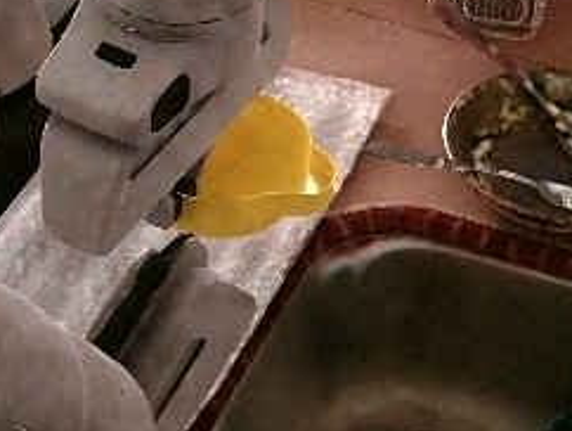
### Compute the depth of the surface at (x=29, y=15) in camera coordinates. Use m. Roughly is fine.
1.3

### What is the Euclidean distance between the surface at (x=197, y=226) and the surface at (x=29, y=15), in m? Roughly is fine.
0.3

### Find the depth of the surface at (x=325, y=129). Use m. Roughly is fine.
1.3

### Is the surface at (x=197, y=226) more than 0.5 meters from where the picture was taken? (yes/no)
Yes.

### Which is nearer to us in this shot, the surface at (x=3, y=351) or the surface at (x=452, y=24)?
surface at (x=3, y=351)

### Say the depth of the surface at (x=388, y=200). Use m. Roughly is fine.
1.3

